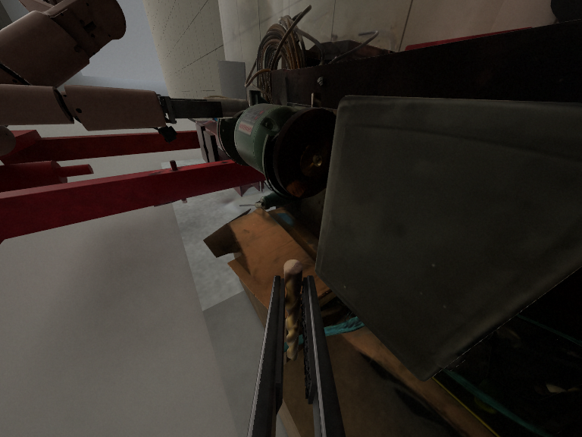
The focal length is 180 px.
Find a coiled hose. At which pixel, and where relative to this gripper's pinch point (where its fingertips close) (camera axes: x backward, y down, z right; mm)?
[288, 40], offset (-765, -910, -15)

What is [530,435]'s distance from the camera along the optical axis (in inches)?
10.13

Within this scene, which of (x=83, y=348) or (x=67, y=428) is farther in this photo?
(x=83, y=348)

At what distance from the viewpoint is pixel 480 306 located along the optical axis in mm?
101

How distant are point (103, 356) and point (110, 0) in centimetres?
86.7

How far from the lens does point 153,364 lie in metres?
0.54

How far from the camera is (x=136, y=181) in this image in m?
0.57

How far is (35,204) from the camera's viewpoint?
47.3 cm

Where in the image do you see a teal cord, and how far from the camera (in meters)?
(333, 330), 0.348 meters

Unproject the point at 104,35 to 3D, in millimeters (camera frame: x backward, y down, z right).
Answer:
(-326, -330, -336)

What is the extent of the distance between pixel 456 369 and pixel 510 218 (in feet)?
1.23

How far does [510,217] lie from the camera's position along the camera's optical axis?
0.265 feet

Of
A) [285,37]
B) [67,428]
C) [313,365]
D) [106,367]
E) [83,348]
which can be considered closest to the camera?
[313,365]

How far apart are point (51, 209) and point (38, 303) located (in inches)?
19.14

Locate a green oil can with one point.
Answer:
(280, 202)

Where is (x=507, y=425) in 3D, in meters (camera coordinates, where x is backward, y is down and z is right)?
(-0.268, 0.307, 0.321)

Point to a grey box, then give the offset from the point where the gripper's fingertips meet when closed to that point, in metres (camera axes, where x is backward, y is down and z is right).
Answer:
(440, 178), offset (0.018, -0.067, 0.079)

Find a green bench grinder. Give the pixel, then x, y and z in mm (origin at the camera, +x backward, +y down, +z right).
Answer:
[305,155], at (-312, -108, 24)

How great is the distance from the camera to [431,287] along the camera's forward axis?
0.12 metres

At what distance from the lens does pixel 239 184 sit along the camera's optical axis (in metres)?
0.77

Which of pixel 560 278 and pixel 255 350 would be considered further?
pixel 255 350

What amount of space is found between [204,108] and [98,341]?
794 millimetres
